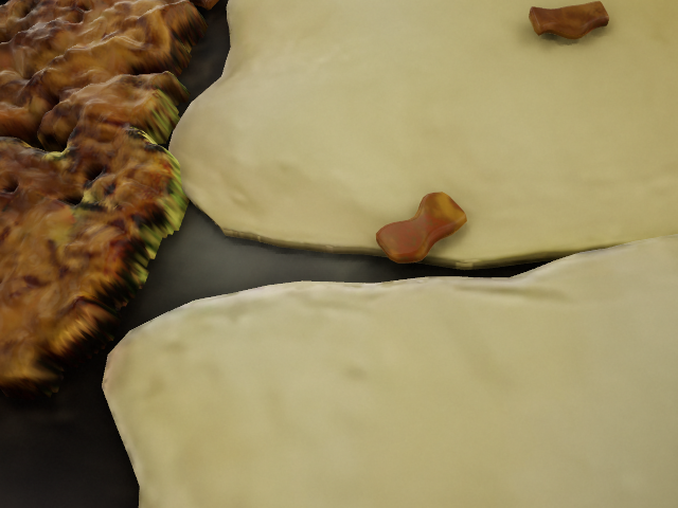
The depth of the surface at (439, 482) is 16.7 cm.
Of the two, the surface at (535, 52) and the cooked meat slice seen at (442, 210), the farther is the surface at (535, 52).
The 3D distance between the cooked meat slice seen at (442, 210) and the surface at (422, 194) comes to 1.5 cm.
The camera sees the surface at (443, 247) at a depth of 21.0 cm.
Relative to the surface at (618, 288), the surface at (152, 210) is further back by 4.2 cm.
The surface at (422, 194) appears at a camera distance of 22.2 cm.
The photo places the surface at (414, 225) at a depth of 20.8 cm.
